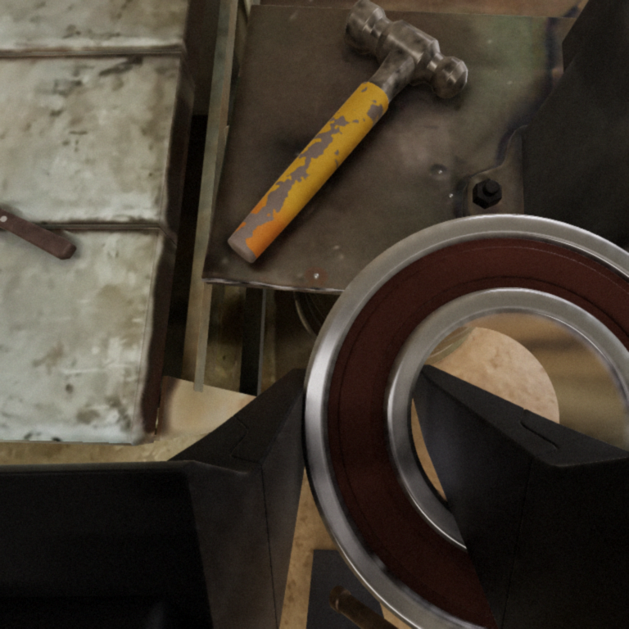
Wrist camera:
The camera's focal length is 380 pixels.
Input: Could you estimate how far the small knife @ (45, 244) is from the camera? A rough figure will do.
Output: 34 cm
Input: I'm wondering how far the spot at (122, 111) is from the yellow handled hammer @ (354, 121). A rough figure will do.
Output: 26 cm
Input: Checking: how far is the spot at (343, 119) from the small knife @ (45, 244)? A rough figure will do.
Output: 27 cm
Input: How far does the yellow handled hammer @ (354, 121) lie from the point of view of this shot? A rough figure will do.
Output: 27 cm
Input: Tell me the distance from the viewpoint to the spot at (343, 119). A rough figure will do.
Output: 27 cm
